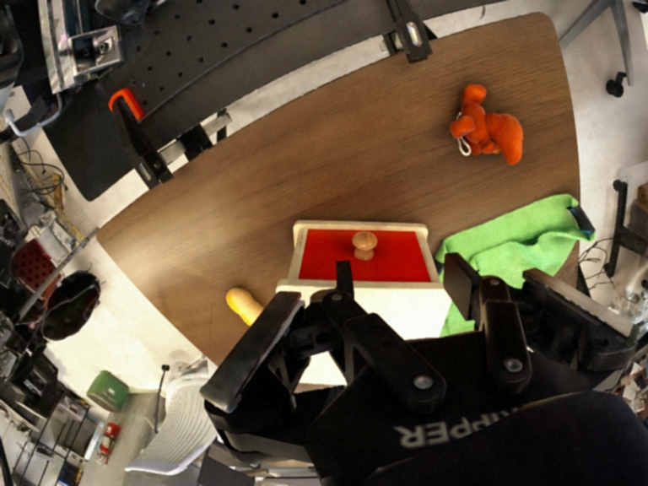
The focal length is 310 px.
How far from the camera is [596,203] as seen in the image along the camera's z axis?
3.251ft

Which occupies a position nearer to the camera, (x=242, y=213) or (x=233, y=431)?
(x=233, y=431)

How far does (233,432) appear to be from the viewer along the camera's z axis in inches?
2.72

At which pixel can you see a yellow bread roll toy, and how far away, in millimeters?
(249,312), 399 millimeters

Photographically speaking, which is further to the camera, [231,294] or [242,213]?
[231,294]

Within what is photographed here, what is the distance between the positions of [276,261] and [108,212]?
1.265m

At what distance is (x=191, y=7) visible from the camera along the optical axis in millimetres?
199

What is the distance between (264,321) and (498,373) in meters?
0.073

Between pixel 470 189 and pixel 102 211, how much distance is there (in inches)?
58.97

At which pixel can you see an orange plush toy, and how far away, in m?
[506, 135], 0.229 m

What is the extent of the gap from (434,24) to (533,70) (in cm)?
72.8

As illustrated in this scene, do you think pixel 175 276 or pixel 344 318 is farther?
pixel 175 276

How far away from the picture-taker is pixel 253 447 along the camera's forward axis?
7.3 cm

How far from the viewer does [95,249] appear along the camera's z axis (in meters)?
1.335

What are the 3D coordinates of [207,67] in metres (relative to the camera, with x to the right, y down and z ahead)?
(-0.103, -0.156, 0.232)

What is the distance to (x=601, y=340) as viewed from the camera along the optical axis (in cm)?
7.0

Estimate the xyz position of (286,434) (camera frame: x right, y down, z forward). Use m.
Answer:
(-0.010, 0.050, 0.070)

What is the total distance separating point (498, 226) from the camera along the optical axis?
1.054 feet

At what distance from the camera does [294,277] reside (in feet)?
0.872
